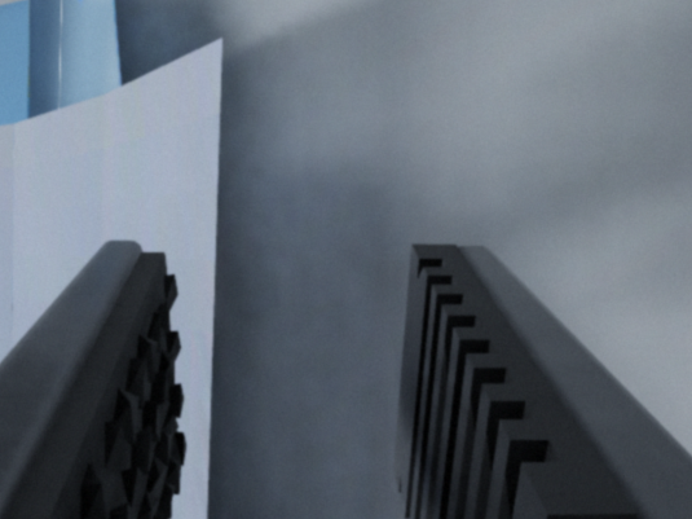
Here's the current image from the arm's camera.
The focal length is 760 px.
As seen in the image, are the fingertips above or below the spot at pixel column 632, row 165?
below
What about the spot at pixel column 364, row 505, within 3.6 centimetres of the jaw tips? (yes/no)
no
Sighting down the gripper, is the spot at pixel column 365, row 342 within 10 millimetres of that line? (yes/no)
no
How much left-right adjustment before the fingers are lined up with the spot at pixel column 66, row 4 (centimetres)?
left: 4.3 centimetres
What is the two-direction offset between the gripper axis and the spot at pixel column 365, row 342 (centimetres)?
right: 1.2 centimetres, then down: 2.0 centimetres
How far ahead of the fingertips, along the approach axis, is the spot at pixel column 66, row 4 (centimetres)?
10.3 centimetres
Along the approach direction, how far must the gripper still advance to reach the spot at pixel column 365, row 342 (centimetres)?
4.7 centimetres
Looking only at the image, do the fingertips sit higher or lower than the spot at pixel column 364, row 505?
higher
